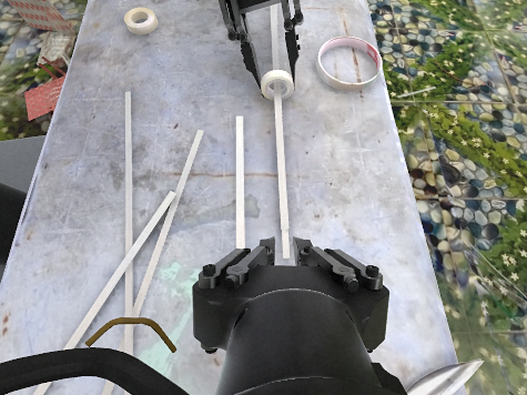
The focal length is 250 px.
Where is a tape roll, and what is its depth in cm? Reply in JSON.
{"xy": [130, 18], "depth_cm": 35.1}
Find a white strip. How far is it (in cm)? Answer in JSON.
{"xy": [155, 216], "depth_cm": 25.8}
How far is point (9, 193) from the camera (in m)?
0.39
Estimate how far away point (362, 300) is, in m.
0.11
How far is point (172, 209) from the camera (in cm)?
26.7
